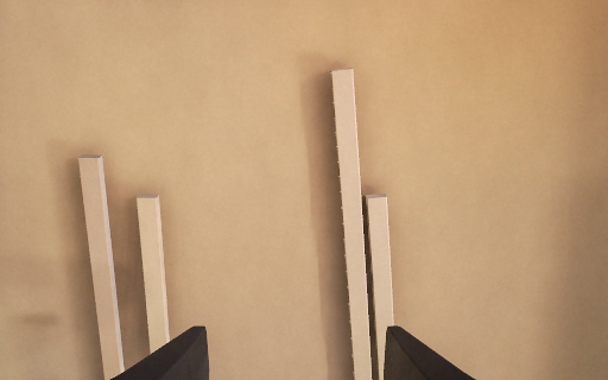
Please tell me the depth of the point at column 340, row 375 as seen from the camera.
7.2 inches.
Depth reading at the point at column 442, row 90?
5.9 inches.
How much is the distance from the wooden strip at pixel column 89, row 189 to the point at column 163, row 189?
0.8 inches.
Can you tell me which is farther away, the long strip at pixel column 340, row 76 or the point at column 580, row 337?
The point at column 580, row 337.
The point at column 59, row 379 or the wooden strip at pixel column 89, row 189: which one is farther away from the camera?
The point at column 59, row 379.
